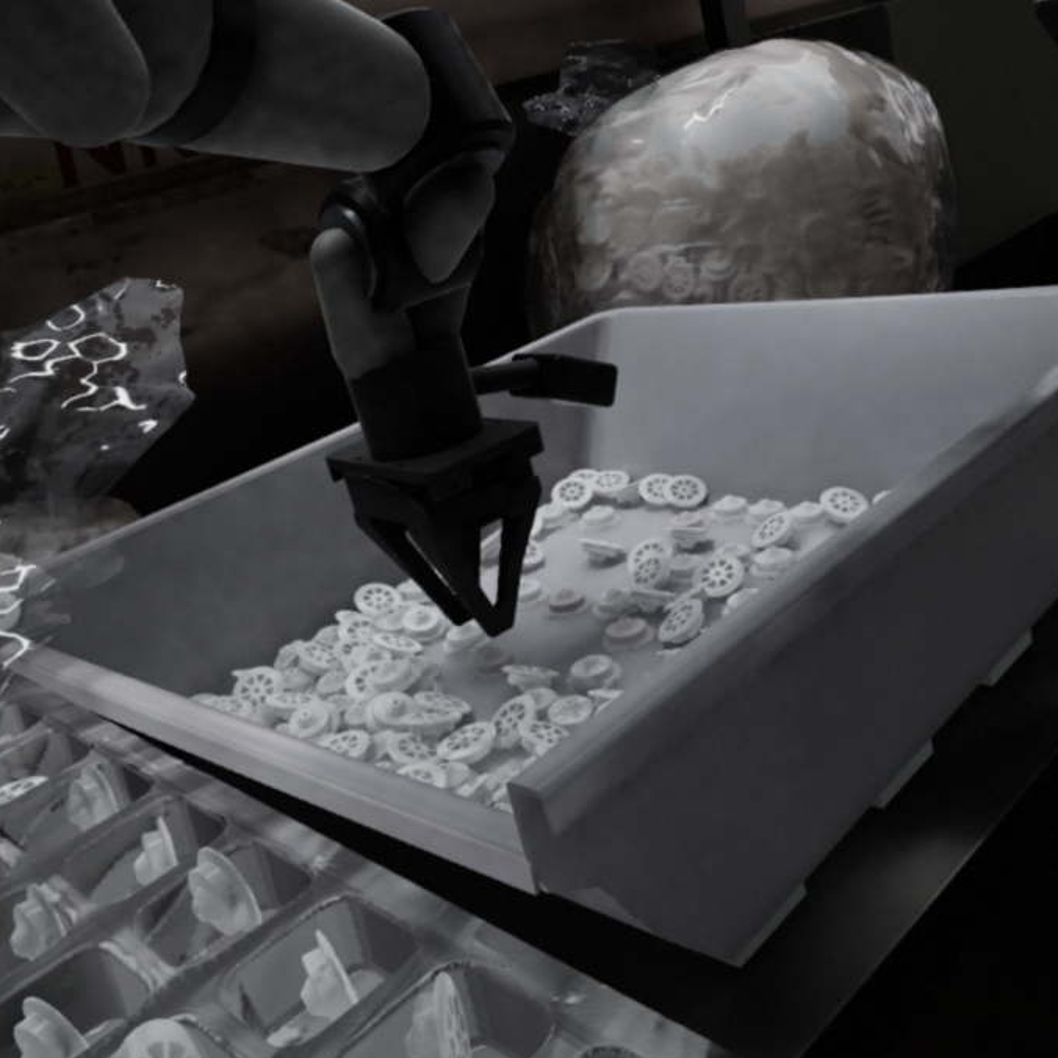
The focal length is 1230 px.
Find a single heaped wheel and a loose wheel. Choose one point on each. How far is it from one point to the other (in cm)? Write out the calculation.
Single heaped wheel: pixel (468, 745), depth ≈ 55.0 cm
Loose wheel: pixel (590, 673), depth ≈ 59.2 cm
Gap in the image plane ≈ 6.1 cm
Depth gap = 59.2 − 55.0 = 4.2 cm
Distance = √(gap in the image plane² + depth gap²) = √(6.1² + 4.2²) = 7.4 cm
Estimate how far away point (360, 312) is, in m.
0.529
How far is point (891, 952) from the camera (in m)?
0.403
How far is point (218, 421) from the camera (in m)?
0.865
